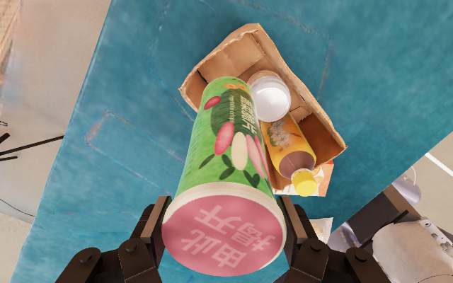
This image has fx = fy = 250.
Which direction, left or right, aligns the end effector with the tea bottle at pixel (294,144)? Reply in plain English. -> Looks like right.
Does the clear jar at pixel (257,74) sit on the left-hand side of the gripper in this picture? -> No.
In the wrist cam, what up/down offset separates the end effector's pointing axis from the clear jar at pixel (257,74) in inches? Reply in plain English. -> That's 1.4 in up, gripper frame.
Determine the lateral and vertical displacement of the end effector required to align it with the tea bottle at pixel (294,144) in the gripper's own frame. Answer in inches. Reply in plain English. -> The gripper should go 4.0 in right and 2.0 in down.
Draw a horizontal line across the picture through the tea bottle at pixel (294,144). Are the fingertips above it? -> No.
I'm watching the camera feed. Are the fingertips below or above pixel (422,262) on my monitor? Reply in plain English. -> In the 2D image, the fingertips are above pixel (422,262).
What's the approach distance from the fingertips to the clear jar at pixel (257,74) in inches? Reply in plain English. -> 12.4 in.
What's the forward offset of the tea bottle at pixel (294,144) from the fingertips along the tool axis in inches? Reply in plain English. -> 8.2 in ahead.
